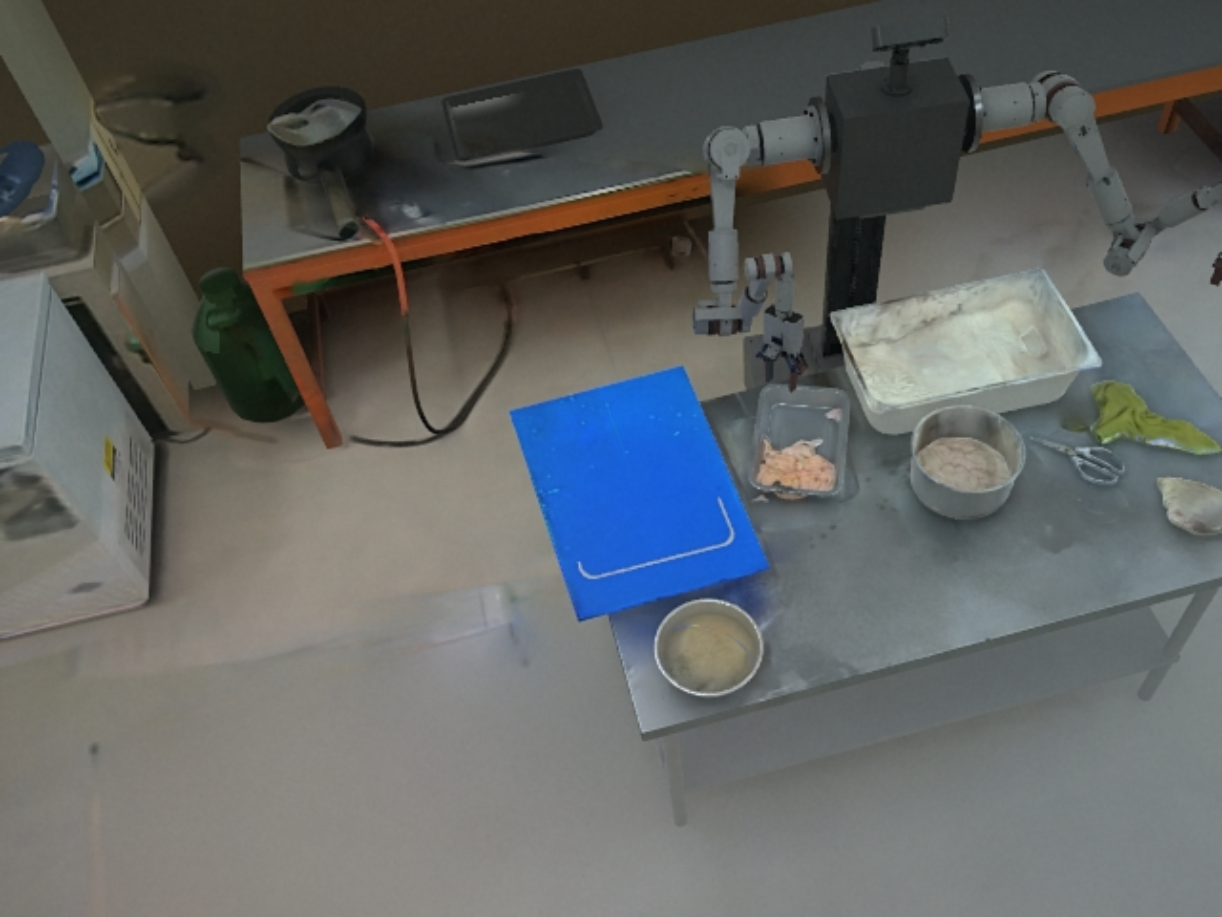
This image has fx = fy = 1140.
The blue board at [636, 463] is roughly 0.4 m across.
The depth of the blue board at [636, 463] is 2.6 m.
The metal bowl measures 0.2 m across.
